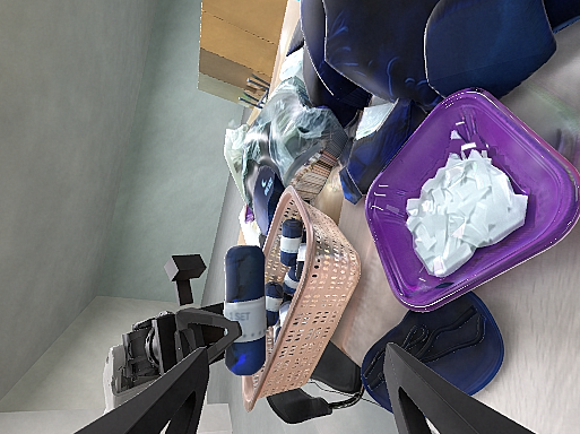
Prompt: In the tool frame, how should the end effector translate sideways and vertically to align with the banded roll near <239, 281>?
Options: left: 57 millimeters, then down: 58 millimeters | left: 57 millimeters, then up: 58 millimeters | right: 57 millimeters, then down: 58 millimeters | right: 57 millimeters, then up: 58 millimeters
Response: left: 57 millimeters, then down: 58 millimeters

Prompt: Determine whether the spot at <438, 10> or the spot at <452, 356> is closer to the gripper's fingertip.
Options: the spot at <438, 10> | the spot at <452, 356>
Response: the spot at <452, 356>

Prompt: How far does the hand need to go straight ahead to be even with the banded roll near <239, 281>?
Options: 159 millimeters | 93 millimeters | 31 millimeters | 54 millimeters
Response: 159 millimeters

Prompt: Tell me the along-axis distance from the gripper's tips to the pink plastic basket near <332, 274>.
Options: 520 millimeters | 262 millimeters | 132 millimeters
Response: 262 millimeters

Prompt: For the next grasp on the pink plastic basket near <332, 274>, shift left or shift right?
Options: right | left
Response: right

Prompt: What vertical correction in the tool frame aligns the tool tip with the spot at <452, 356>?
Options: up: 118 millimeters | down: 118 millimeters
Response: down: 118 millimeters

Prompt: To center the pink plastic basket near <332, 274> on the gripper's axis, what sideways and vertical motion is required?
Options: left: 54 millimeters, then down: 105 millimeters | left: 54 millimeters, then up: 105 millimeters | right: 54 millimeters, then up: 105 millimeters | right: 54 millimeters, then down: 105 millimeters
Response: right: 54 millimeters, then down: 105 millimeters

